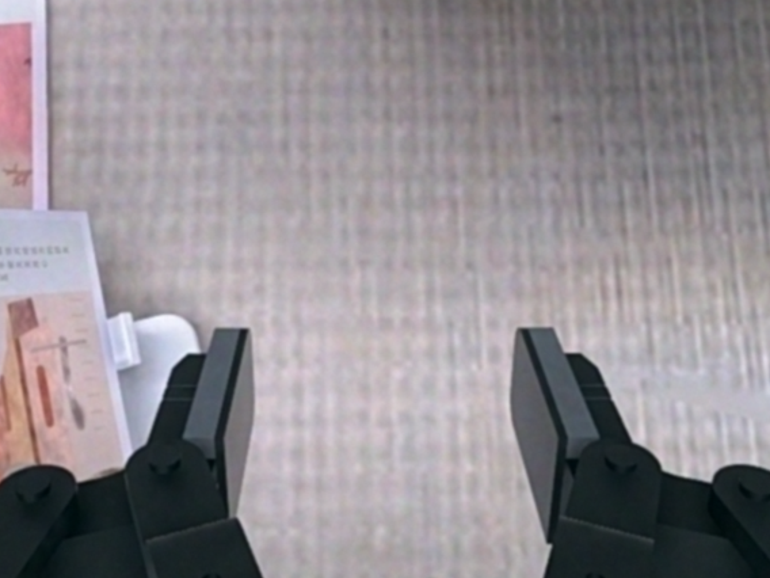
Which way is the spot at 155,155 from the fingertips, left or right, and how far?
[1] left by 8.2 cm
[2] right by 8.2 cm
[1] left by 8.2 cm
Along the approach direction, how far is the spot at 155,155 past the fingertips?
[1] 25.5 cm
[2] 17.9 cm
[2] 17.9 cm
